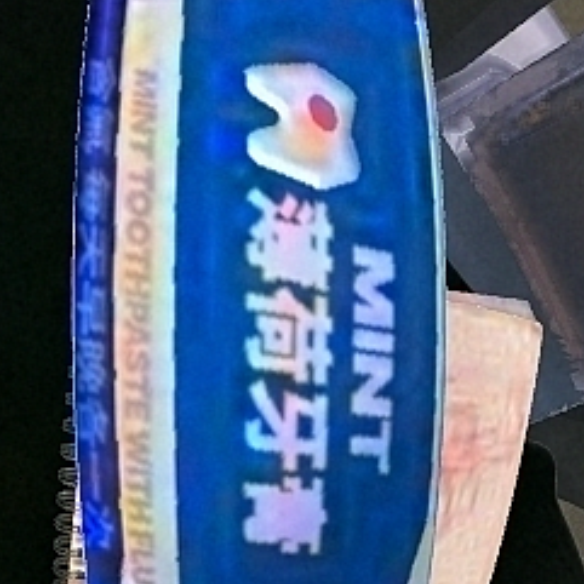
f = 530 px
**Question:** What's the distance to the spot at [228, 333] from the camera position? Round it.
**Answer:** About 3 inches.

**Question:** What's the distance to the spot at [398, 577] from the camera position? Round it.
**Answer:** About 3 inches.

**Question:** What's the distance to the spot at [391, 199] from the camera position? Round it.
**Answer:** About 3 inches.

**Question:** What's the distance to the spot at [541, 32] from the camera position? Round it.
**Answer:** About 24 inches.

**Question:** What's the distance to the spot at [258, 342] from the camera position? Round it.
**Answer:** About 3 inches.

